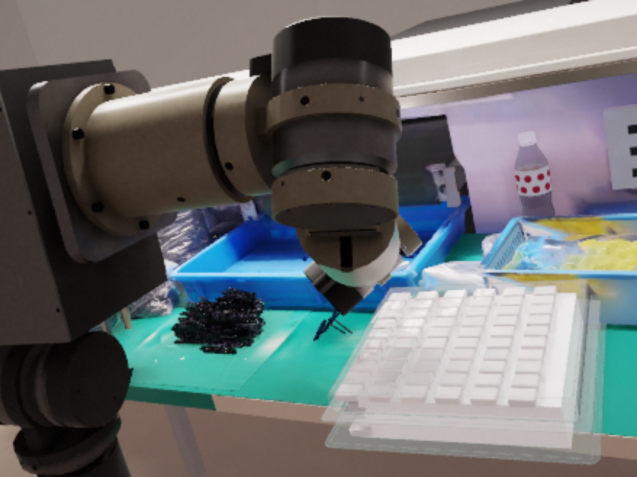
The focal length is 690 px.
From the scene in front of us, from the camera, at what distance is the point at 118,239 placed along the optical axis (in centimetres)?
69.4

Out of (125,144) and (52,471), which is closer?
(125,144)

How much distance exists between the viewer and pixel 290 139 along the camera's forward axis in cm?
56.5

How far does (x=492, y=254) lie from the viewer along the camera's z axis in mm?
1124

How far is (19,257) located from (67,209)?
8.2 cm

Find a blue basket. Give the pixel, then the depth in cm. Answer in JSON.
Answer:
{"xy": [615, 251], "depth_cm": 107.5}

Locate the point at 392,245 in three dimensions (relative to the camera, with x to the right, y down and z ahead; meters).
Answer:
(0.073, 0.007, 0.693)

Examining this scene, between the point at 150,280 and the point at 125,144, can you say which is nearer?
the point at 125,144

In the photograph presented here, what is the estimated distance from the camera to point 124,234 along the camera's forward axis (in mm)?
689

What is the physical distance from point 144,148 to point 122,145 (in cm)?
2.4

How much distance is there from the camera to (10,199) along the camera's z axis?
2.131ft

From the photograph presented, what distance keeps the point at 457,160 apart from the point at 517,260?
1.215ft

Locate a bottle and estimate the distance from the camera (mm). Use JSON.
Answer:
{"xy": [534, 195], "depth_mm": 1295}

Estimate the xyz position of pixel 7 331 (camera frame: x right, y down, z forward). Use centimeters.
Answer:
(-31.4, 9.4, 70.2)

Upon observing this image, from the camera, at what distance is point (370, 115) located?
0.557m

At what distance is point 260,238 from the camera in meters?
1.696

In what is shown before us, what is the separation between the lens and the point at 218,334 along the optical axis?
1227mm

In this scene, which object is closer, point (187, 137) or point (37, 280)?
point (187, 137)

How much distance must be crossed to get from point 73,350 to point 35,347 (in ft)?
0.213
